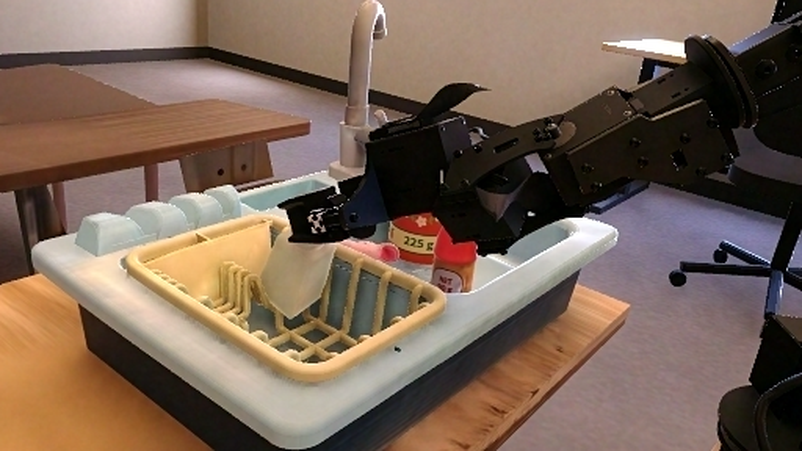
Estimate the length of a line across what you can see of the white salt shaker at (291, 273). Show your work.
Physical size ≈ 4.4 cm
Edge pixels: (264, 265), (323, 284)
Size in pixels = sqrt((323 - 264)^2 + (284 - 265)^2) = 62 px
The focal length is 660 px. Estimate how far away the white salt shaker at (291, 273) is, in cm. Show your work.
Depth = focal length * physical size / size in pixels = 660 * 4.4 / 62 = 46.8 cm
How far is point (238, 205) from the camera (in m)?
0.521
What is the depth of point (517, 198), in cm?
33.4
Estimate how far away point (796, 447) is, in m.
0.356
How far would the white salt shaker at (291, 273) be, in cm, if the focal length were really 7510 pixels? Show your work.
Depth = focal length * physical size / size in pixels = 7510 * 4.4 / 62 = 533.0 cm
